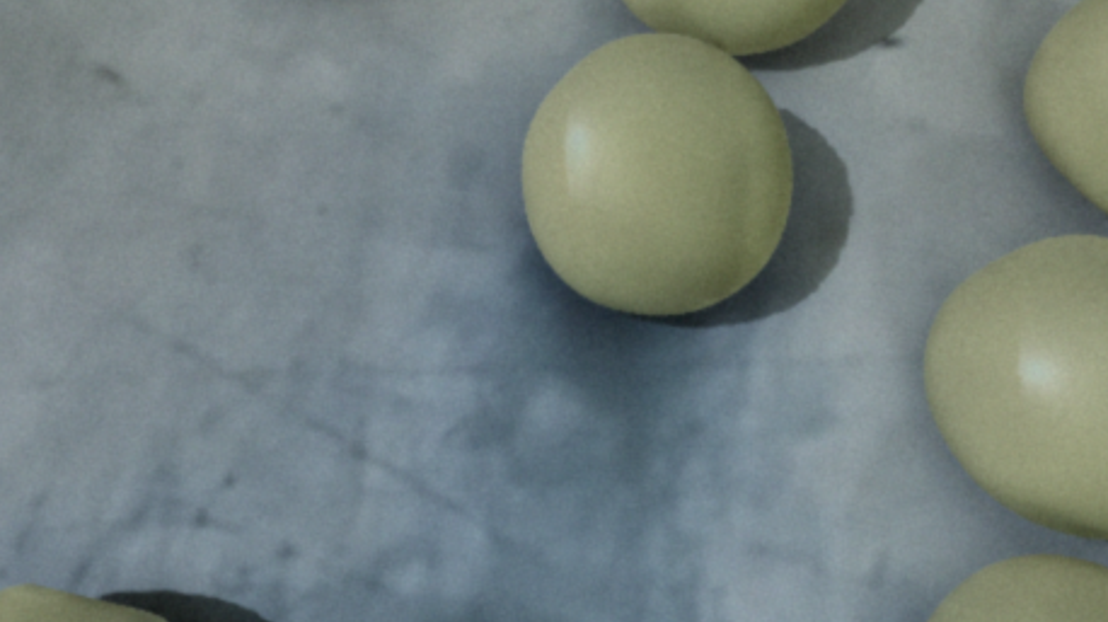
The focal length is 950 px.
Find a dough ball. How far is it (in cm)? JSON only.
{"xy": [635, 175], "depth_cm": 18.3}
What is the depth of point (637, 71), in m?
0.19
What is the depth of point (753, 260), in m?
0.19
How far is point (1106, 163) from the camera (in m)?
0.20
